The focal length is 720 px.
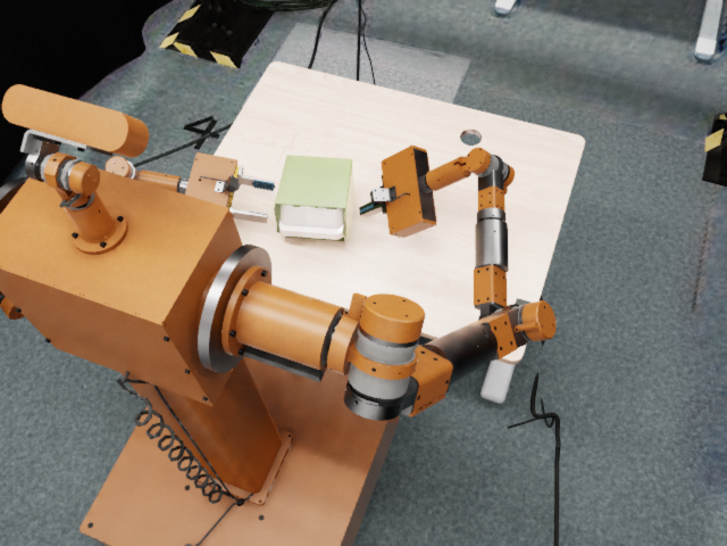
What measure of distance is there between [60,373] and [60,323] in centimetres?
124.6

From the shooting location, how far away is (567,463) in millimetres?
1885

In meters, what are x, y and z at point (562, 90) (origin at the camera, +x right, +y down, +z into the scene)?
(0.710, -0.649, 2.564)

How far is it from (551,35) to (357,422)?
1.758 meters

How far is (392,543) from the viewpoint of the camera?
5.917 feet

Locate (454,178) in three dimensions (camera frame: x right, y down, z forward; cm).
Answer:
(16.8, -17.5, 132.6)

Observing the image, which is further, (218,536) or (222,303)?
(218,536)

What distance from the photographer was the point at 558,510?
5.954 ft

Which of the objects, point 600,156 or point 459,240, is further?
point 600,156

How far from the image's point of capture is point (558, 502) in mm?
1824

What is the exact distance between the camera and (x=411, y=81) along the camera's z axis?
262.2cm

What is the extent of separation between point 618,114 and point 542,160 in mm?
1037

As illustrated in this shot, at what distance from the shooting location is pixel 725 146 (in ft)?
7.833

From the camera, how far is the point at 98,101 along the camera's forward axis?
2.643 metres

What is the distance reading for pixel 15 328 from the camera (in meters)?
2.171

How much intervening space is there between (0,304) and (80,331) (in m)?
0.520

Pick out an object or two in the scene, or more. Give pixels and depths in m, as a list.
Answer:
- green box (302,205): 1.432 m
